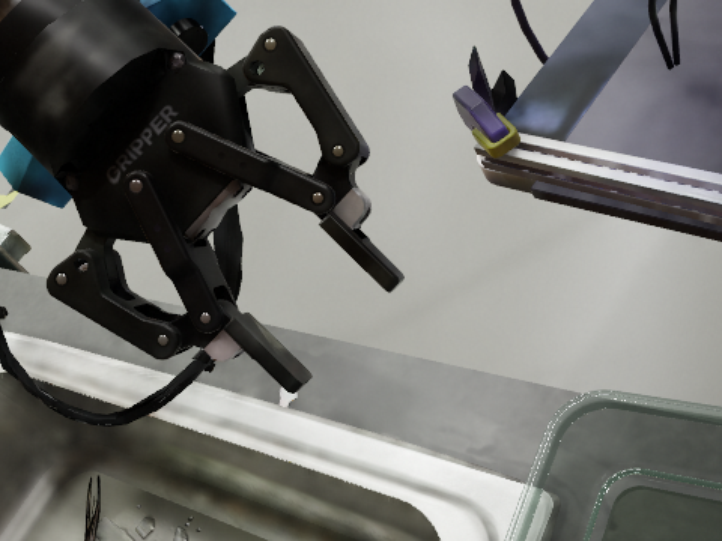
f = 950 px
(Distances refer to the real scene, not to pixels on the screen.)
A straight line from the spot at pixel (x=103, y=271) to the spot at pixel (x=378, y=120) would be 1.95 metres long.
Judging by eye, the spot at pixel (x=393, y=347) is 1.80 metres from the camera.
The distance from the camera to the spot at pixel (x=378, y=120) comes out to 2.29 metres.
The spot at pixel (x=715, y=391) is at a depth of 1.44 metres.
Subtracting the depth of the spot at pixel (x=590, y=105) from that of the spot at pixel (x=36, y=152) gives -0.42 metres.
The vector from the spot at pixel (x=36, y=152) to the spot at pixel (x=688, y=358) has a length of 1.32 metres.
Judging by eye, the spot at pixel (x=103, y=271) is 0.38 metres from the camera.
